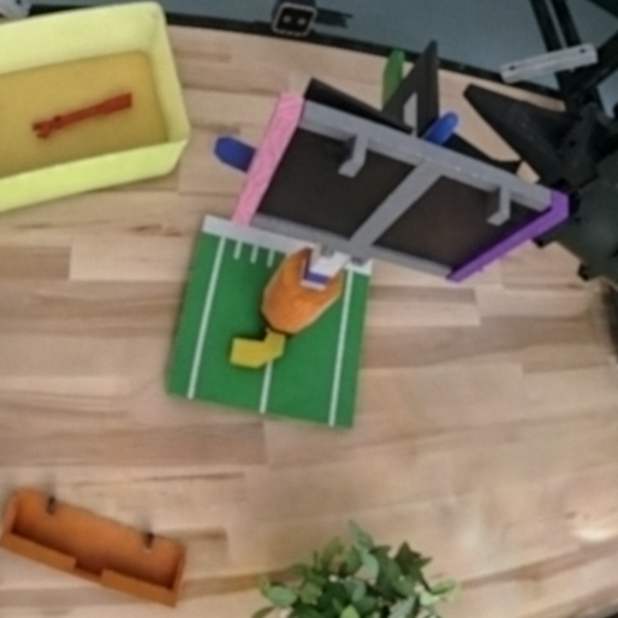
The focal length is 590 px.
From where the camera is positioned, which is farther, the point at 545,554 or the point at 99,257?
the point at 545,554

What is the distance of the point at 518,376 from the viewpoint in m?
0.614

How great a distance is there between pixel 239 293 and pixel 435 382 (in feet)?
0.709

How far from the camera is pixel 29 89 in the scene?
0.543 m

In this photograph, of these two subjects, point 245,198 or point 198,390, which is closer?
point 245,198

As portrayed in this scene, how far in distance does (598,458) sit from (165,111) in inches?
24.33

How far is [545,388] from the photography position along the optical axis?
0.619 m

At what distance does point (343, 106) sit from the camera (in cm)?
24.9

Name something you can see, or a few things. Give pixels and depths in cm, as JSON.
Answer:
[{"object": "yellow bin", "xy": [91, 64], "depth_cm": 57.3}, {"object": "green plant", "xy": [330, 604], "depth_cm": 37.3}, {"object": "orange tray", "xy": [113, 564], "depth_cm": 44.2}]

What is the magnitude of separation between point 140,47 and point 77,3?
1197 millimetres

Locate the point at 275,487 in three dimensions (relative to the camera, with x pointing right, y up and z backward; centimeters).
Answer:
(-3.2, -15.7, -50.5)

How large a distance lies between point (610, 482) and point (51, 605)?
60.7 cm

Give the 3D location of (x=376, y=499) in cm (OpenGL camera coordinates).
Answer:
(6.0, -17.8, -52.7)

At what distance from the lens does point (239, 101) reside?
614mm

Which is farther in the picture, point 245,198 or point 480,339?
point 480,339

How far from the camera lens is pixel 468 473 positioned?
1.842ft

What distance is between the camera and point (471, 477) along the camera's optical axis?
1.840 feet

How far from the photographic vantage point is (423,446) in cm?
55.7
